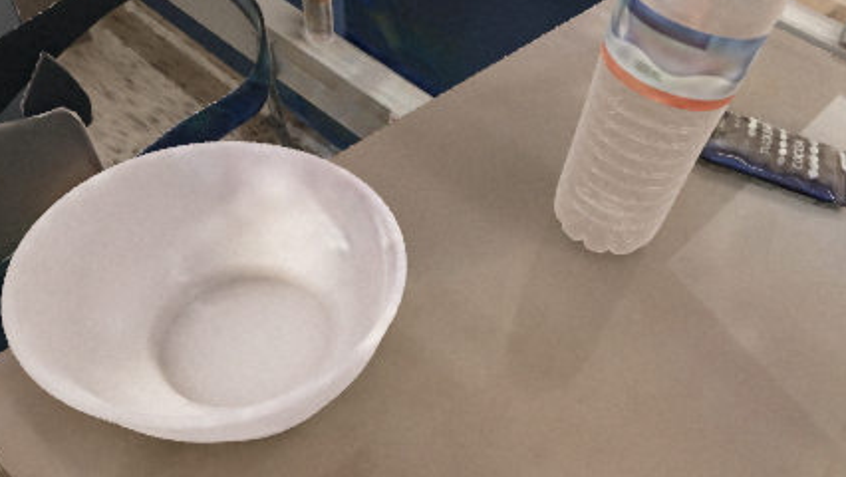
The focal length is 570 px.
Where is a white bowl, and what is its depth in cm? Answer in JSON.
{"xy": [169, 243], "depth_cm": 24.6}
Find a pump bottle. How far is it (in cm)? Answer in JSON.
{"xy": [318, 20], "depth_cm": 111.8}
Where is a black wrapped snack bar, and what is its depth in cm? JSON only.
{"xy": [759, 142], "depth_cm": 38.8}
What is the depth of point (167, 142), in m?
0.39
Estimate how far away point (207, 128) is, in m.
0.40
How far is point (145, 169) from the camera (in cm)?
22.8
